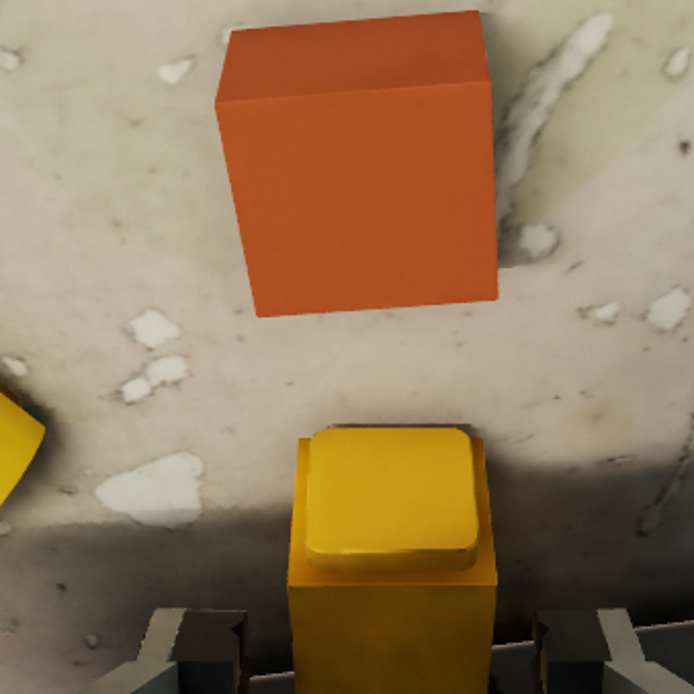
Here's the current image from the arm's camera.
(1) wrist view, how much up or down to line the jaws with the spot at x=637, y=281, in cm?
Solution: About 6.0 centimetres up.
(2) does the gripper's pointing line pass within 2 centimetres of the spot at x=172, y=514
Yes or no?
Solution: No.
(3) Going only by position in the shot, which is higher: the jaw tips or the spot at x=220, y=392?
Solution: In the shot, the spot at x=220, y=392 appears higher than the jaw tips.
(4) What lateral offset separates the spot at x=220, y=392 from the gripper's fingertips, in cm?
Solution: That's 2.8 centimetres to the left.
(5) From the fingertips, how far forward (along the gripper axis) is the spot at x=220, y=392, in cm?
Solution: The spot at x=220, y=392 is 1.3 centimetres ahead.
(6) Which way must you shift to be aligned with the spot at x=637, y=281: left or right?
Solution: Looks like right.
